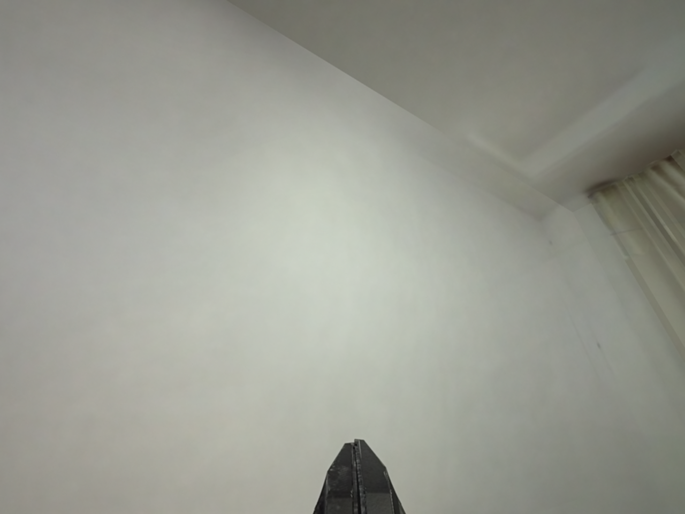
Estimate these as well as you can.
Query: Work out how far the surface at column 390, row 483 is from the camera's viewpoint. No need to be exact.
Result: It's roughly 9 centimetres from the lens.
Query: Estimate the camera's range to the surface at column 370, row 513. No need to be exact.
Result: It's roughly 8 centimetres from the lens.
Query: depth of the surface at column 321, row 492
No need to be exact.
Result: It's about 9 centimetres away.
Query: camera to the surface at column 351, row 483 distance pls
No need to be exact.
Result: The camera is 9 centimetres from the surface at column 351, row 483.
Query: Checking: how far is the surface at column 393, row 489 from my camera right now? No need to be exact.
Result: I'd estimate 9 centimetres.
